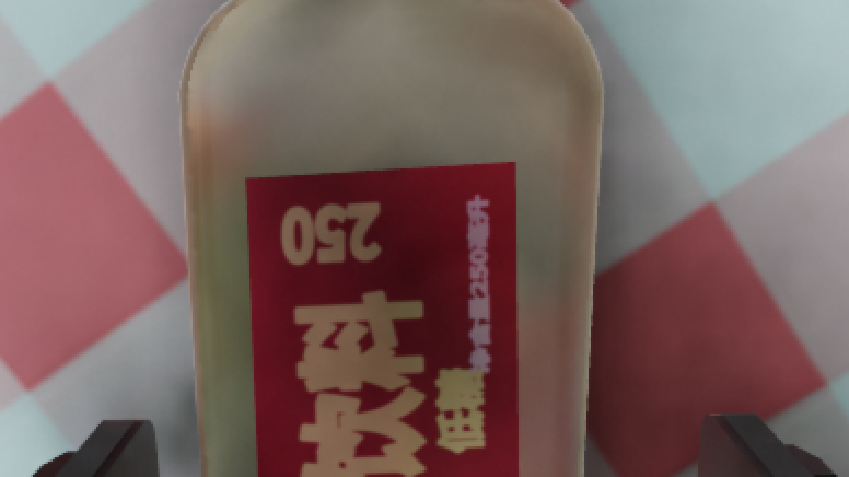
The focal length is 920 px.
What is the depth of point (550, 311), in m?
0.125
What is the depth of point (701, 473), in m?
0.143
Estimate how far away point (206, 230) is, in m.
0.123
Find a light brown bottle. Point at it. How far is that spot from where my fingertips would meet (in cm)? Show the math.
Where the fingertips would meet: pixel (426, 456), depth ~ 15.1 cm
Light brown bottle: pixel (414, 259), depth ~ 12.3 cm
Ahead = object depth - fingertip depth = 12.3 - 15.1 = -2.8 cm
Right of the fingertips ~ -0.3 cm
Down from the fingertips ~ -3.1 cm
Distance = sqrt(ahead**2 + right**2 + down**2) = sqrt((-2.8)**2 + (-0.3)**2 + (-3.1)**2) = 4.2 cm
